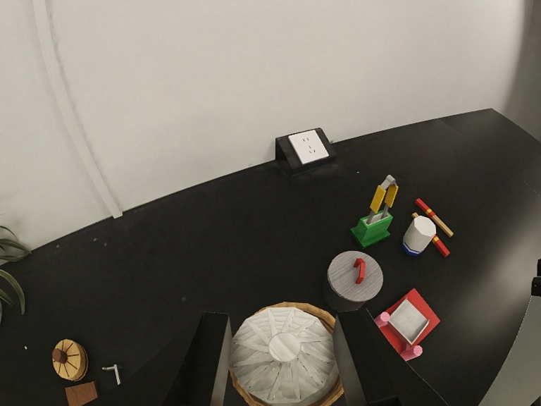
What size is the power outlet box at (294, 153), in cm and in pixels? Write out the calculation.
Actual span ≈ 16.3 cm
Edge pixels: (274, 160), (329, 142)
Apparent span = √((329 − 274)² + (160 − 142)²) = 58 px
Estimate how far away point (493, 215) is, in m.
0.485
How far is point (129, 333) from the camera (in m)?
0.305
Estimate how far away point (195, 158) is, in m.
0.525
